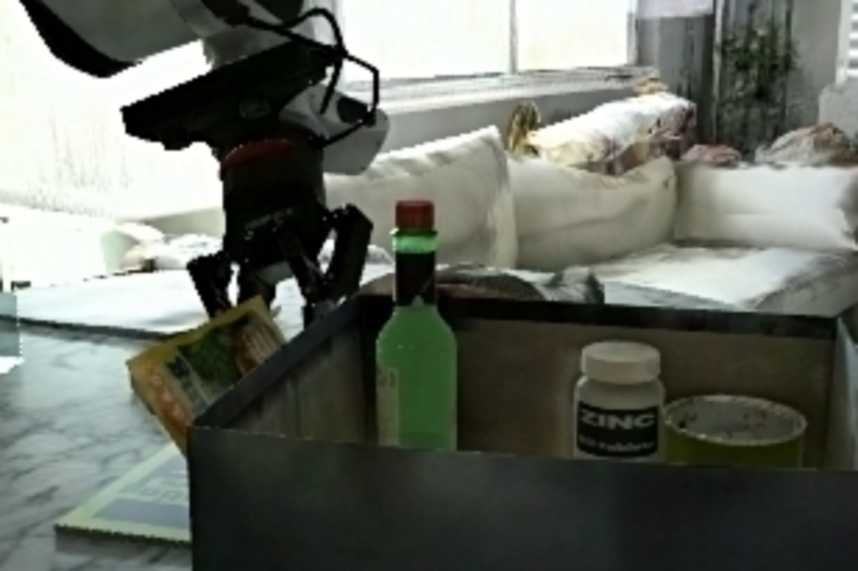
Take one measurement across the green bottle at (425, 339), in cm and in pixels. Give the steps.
Actual span ≈ 4.8 cm
Endpoints: (376, 339), (456, 339)
Apparent span = 456 − 376 = 80 px
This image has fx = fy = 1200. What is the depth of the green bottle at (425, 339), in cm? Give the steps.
Depth = focal length × actual span ÷ apparent span = 1200 × 4.8 ÷ 80 = 72.0 cm
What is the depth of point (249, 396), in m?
0.606
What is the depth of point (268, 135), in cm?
84.2
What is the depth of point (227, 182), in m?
0.844
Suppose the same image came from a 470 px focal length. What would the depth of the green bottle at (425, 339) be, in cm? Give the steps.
Depth = focal length × actual span ÷ apparent span = 470 × 4.8 ÷ 80 = 28.2 cm
